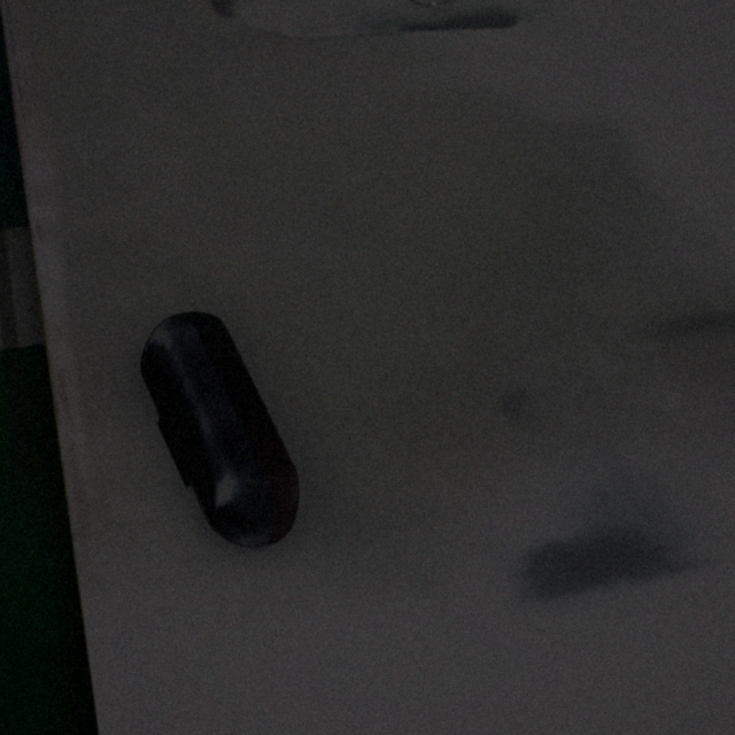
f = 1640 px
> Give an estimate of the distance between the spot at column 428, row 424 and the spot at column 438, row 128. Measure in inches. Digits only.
4.0
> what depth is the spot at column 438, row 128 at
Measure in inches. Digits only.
18.8
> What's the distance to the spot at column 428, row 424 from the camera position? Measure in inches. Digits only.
16.5
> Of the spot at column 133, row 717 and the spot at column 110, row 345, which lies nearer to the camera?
spot at column 133, row 717
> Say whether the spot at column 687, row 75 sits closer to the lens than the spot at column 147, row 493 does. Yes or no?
No
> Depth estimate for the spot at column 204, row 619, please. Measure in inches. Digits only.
15.2
